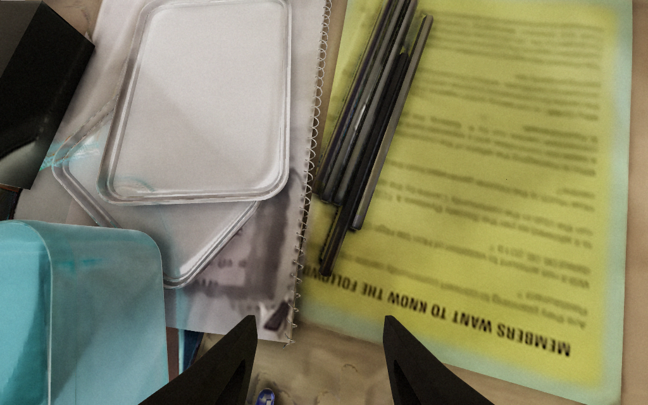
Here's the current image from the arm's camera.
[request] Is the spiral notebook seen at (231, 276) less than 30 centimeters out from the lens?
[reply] Yes
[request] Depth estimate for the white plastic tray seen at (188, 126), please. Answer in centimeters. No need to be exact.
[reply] Around 16 centimeters
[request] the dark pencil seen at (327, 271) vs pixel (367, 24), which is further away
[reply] Pixel (367, 24)
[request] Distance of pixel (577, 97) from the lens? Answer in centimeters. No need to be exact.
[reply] Around 16 centimeters
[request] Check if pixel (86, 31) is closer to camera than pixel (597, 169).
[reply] No
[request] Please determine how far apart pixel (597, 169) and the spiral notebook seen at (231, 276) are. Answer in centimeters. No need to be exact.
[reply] Around 24 centimeters
